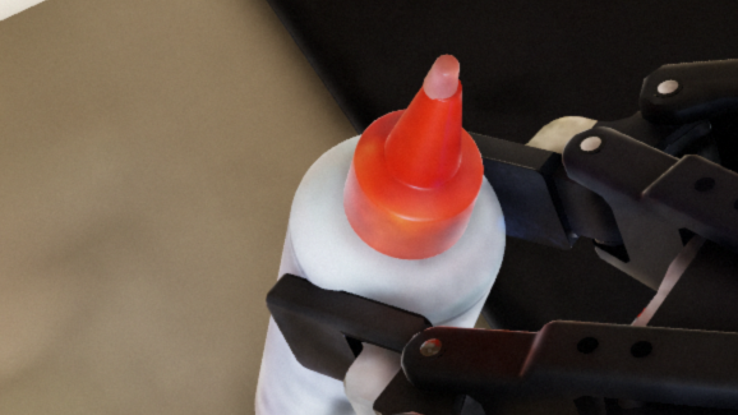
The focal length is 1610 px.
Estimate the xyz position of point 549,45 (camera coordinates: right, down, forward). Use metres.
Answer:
(0.052, -0.047, 0.462)

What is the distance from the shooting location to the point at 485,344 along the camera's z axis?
0.27 meters

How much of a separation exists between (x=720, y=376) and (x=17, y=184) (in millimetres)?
244

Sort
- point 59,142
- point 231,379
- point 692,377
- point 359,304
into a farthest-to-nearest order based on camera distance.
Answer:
point 59,142, point 231,379, point 359,304, point 692,377

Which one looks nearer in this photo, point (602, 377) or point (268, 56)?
point (602, 377)

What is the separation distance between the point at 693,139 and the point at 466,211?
4.9cm

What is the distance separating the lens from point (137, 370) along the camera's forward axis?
41.1 centimetres

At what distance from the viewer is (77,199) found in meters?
0.43

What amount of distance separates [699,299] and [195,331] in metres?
0.18

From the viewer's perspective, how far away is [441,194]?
0.932 feet

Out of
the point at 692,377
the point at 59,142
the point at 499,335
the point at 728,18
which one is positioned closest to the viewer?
the point at 692,377

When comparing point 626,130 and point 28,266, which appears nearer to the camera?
point 626,130

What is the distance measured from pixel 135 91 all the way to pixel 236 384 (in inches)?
3.72

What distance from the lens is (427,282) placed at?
11.68 inches

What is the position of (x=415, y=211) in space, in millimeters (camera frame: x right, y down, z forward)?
(8, 1, 283)

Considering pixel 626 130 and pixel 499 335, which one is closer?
pixel 499 335

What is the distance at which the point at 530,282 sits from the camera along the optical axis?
42.2cm

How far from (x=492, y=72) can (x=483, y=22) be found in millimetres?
17

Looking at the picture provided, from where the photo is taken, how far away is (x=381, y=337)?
286 millimetres

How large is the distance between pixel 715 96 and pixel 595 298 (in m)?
0.13

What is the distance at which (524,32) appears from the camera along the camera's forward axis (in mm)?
464

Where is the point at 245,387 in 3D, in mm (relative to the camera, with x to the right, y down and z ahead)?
(-32, 46, 412)

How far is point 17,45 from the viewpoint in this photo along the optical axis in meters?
0.46
